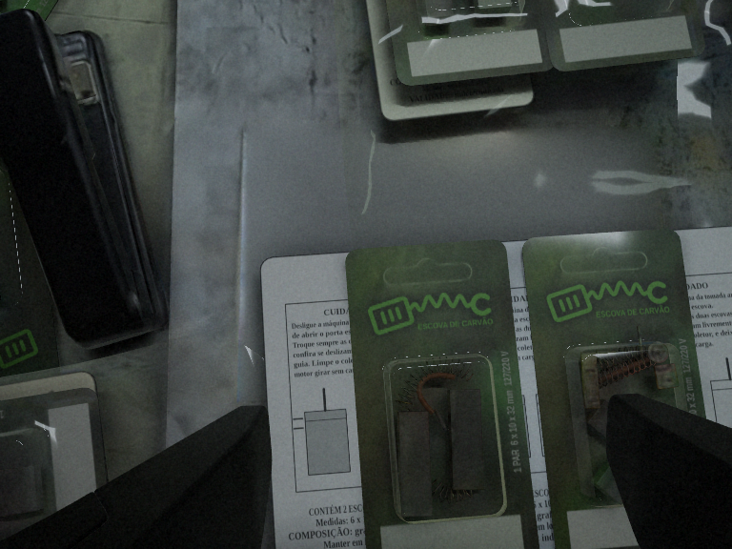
So is the black stapler at [99, 204] left of the fingers, or right of them?
A: right
B: left
Answer:
B
So is pixel [251, 208] left of the fingers, or right of them?
A: left
B: right
Answer:
A
So is pixel [13, 61] left of the fingers, or right of them?
A: left
B: right
Answer:
A
So is pixel [723, 413] left of the fingers, or right of them?
A: right
B: left
Answer:
A
how far is the green blister card at [418, 457] in front of gripper along the direction its pointing
A: 2.2 inches
B: 3.8 inches
Answer:
B
Report the distance the black stapler at [99, 204] lies ahead of the fingertips along the gripper's heading.
A: 3.2 inches
B: 4.8 inches
C: 1.4 inches
D: 2.1 inches
Answer:
B
